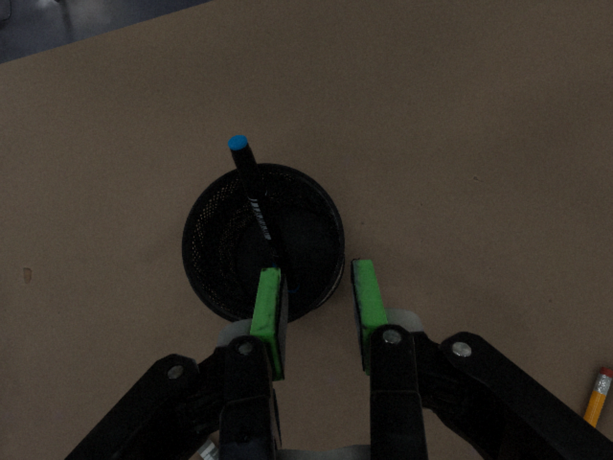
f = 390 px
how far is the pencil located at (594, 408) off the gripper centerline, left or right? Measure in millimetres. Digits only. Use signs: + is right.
179
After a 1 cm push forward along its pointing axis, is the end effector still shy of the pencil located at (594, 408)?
yep
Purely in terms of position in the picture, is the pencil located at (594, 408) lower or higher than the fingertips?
lower
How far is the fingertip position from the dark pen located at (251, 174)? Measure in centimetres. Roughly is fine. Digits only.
7
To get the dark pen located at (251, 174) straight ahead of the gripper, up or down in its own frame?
up
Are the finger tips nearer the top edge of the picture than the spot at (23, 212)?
nope
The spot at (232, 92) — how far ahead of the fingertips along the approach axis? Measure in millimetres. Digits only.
204
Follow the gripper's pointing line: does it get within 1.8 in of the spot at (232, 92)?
nope
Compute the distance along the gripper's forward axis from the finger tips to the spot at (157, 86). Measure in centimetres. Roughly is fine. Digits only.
21
